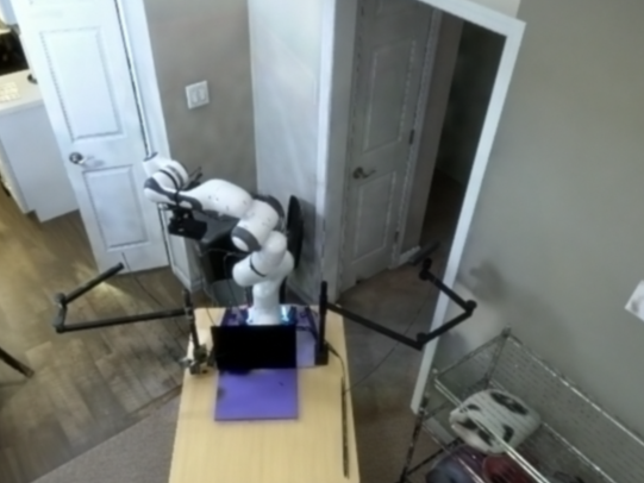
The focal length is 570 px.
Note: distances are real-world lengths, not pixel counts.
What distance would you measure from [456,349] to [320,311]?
79.5 centimetres

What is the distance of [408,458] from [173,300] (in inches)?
76.03

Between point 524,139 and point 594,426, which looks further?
point 594,426

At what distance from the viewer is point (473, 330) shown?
8.068ft

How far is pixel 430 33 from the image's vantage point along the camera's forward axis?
2.933m

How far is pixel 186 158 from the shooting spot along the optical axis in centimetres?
314.2

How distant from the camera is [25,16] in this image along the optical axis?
2712 millimetres

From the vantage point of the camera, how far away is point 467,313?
210.0 cm

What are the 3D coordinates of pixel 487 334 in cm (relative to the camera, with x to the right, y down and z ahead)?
(69.8, 39.7, 239.6)

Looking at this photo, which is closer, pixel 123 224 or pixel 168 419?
pixel 168 419

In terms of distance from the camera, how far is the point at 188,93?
2.933 m

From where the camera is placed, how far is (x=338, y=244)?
3.314 m

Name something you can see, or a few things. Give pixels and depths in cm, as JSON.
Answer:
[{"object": "thin black panel", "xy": [258, 359], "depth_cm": 231.9}, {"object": "white door", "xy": [80, 29], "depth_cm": 282.5}]

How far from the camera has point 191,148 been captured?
3.126 m

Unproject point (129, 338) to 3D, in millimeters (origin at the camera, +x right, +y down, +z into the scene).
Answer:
(-1182, 596, 3434)

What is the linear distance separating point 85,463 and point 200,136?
1.811 m

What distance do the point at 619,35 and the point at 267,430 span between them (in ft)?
5.659

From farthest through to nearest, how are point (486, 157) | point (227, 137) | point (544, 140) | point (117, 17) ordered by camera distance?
point (227, 137) > point (117, 17) > point (486, 157) > point (544, 140)
